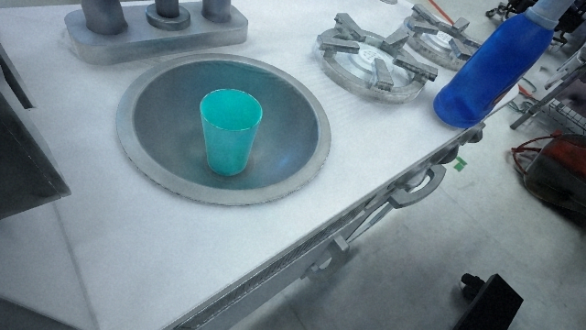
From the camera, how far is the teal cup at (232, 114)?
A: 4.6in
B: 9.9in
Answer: B
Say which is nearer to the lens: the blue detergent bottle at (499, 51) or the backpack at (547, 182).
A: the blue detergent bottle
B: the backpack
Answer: A
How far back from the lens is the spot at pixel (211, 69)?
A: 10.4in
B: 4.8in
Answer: A
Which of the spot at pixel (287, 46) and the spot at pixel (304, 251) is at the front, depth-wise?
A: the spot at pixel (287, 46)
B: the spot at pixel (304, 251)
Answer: B
